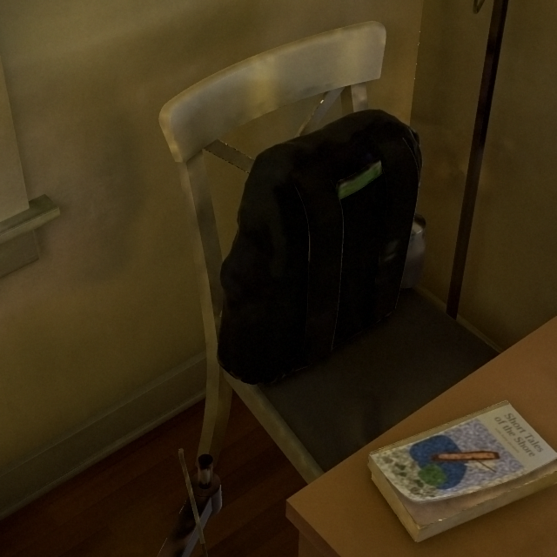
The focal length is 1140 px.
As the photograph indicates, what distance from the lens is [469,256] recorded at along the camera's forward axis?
2466mm

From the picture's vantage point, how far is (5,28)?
64.17 inches

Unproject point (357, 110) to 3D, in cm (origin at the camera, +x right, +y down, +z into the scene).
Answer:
(13.2, -28.1, 190.6)

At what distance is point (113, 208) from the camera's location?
78.14 inches

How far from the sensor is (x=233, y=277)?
1.75m

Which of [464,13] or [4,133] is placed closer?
[4,133]

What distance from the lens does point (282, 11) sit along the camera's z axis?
197.9 centimetres

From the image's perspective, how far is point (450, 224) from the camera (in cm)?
247.0

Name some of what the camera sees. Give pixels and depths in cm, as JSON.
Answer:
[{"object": "backpack", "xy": [312, 273], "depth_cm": 169.4}]

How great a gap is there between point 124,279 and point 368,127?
61.5cm

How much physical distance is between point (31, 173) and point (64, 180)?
0.229 ft

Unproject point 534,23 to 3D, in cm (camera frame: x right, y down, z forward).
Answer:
(45.2, -44.9, 201.2)

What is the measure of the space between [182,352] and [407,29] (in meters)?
0.80

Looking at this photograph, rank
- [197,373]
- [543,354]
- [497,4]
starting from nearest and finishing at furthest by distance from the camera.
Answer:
[543,354], [497,4], [197,373]

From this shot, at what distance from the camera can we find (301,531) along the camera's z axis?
4.581 ft

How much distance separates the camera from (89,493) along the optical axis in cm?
229.2

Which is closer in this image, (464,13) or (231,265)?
(231,265)

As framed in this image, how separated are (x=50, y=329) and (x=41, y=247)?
0.20 metres
